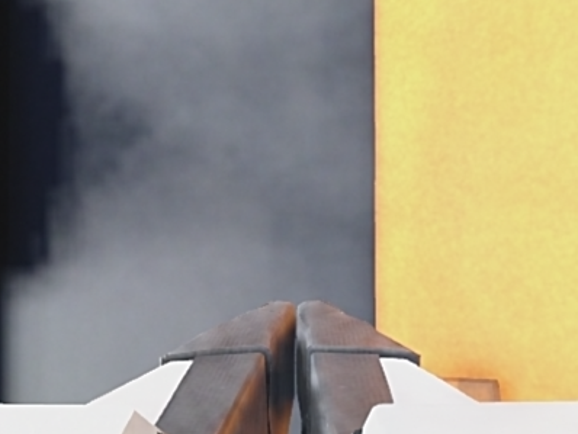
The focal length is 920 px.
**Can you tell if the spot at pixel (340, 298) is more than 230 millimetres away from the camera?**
Yes.

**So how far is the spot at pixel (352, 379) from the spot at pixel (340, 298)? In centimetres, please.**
~27.8 centimetres

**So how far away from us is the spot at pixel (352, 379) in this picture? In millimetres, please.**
95 millimetres, roughly.

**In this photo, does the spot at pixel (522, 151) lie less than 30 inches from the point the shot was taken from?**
Yes.

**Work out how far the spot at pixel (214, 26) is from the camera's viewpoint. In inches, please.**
Estimated at 16.8 inches.

